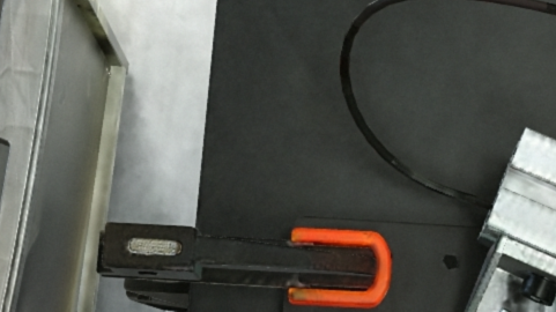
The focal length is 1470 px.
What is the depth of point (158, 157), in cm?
131.1
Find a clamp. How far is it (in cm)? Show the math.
Position in the image: (215, 260)
Endpoints: (97, 265), (390, 274)
Size in the image = sqrt((390 - 97)^2 + (274 - 265)^2) = 293 px
True size ≈ 10.9 cm
Depth = focal length * true size / size in the image = 1470 * 10.9 / 293 = 54.7 cm
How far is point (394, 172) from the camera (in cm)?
58.4
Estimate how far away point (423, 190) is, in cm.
58.1
